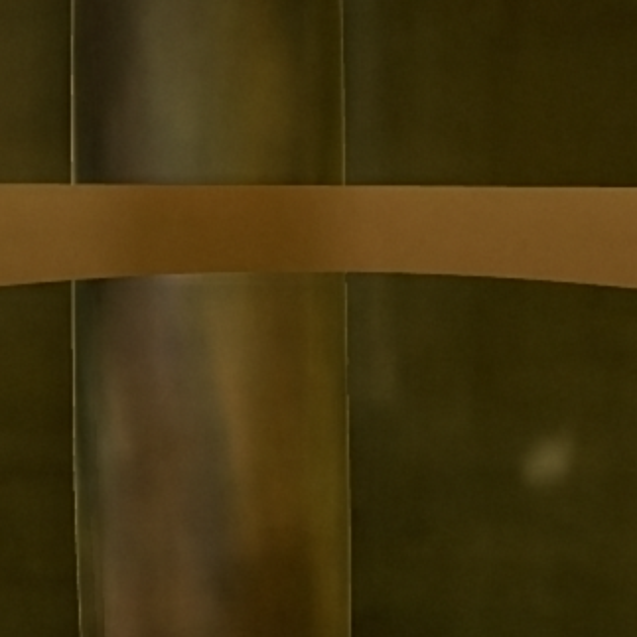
Is the spot at (x=523, y=288) or is the spot at (x=150, y=519) the farther one from the camera?
Answer: the spot at (x=523, y=288)
Is the spot at (x=154, y=476) or is the spot at (x=365, y=476) the farther one from the camera?
Answer: the spot at (x=365, y=476)
Taking 4.4 centimetres as the threshold, is the spot at (x=129, y=42) beyond it from the camera? Return a boolean.
Answer: true
How far is the spot at (x=154, y=476) to the spot at (x=150, y=519) (cm)?
Answer: ~0.4 centimetres
Estimate the camera's range to the spot at (x=190, y=87). I need it in cm.
Answer: ~9.9 centimetres
